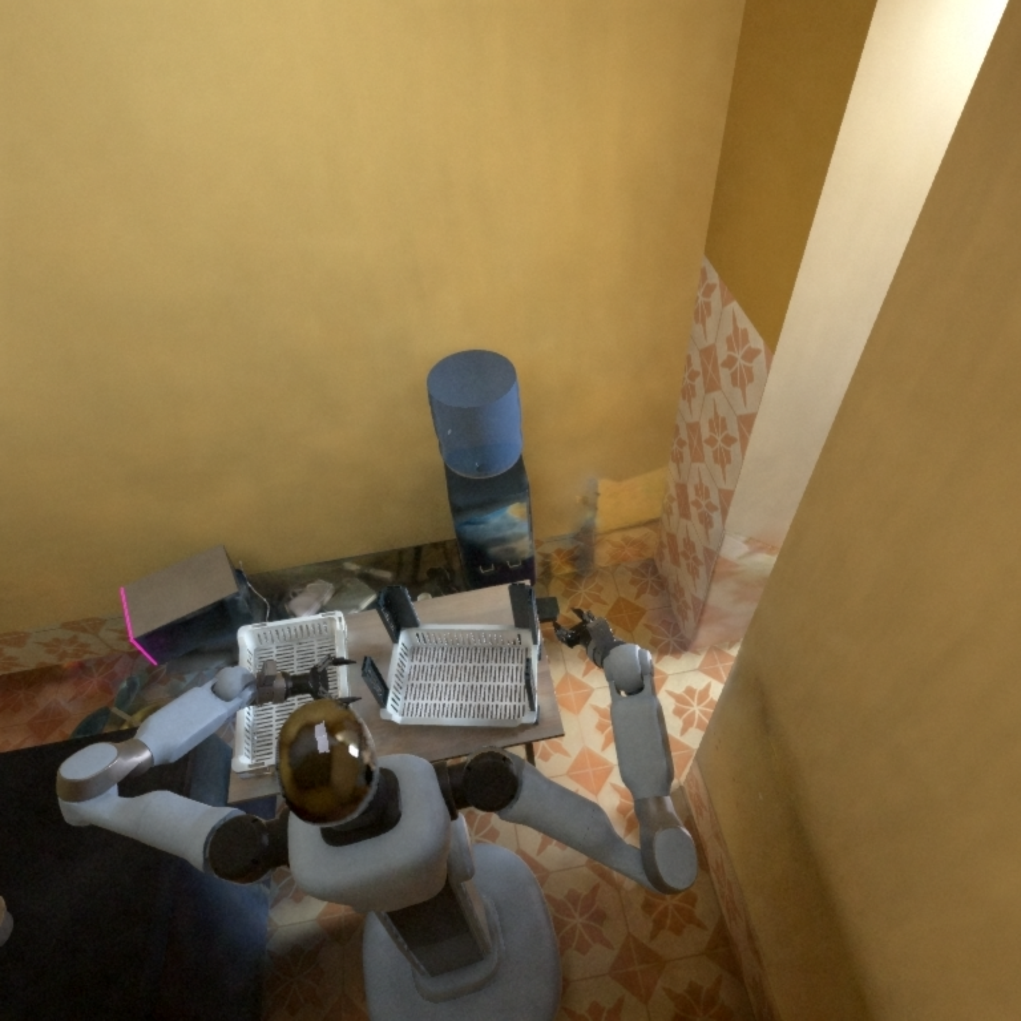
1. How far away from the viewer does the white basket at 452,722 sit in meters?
1.75
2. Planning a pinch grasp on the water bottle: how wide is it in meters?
0.26
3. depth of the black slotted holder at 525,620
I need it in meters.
1.85
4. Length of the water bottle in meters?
0.38
